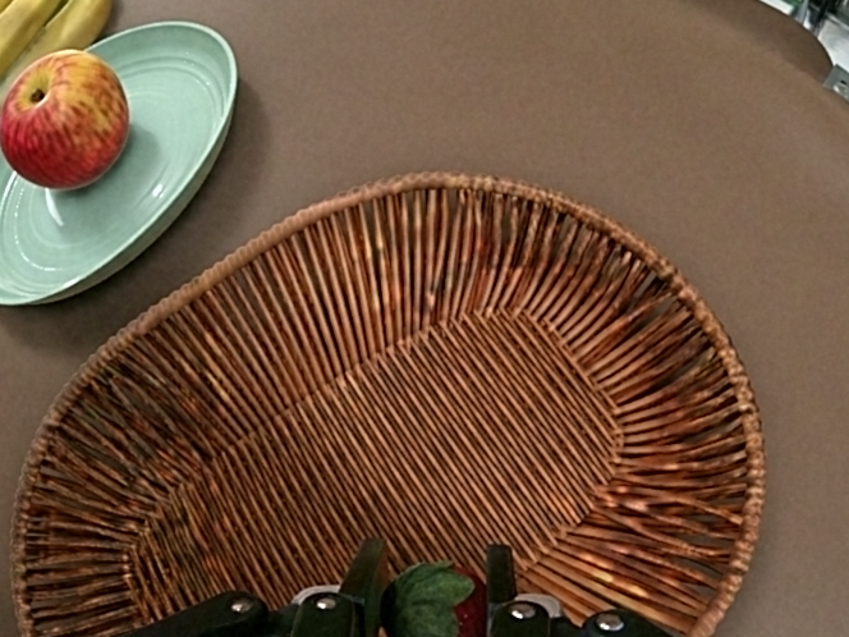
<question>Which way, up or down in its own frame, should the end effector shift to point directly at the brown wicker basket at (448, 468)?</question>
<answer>Up</answer>
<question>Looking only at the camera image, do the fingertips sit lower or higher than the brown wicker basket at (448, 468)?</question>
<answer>Lower</answer>
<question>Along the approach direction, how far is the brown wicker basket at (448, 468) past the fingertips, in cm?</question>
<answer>3.4 centimeters</answer>
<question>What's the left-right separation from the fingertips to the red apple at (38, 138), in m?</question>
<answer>Left 0.192 meters</answer>
